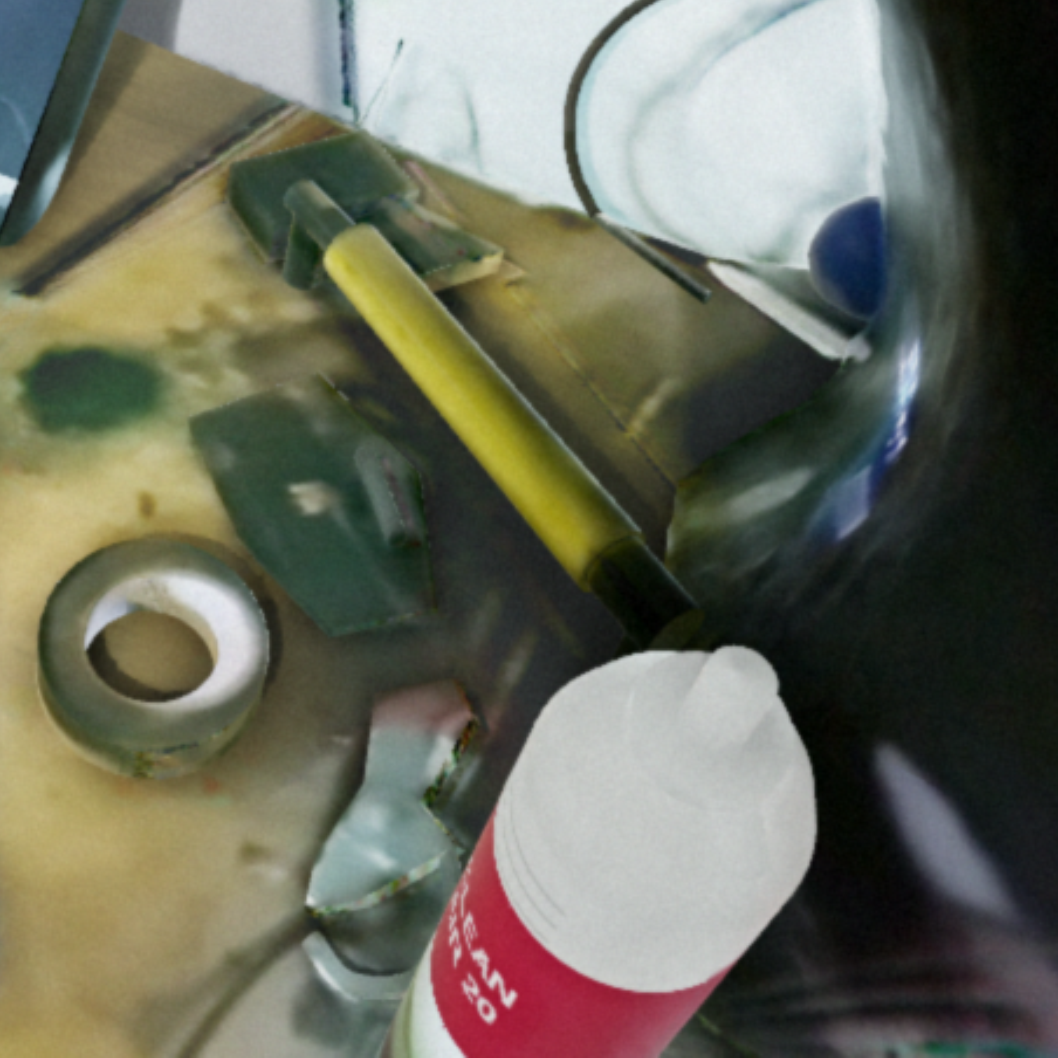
What's the tape roll near (141,567)'s width?
[1] 0.041 m
[2] 0.063 m
[3] 0.027 m

2

Give me the range from the camera to the tape roll near (141,567).
[1] 0.505 m
[2] 0.894 m

1

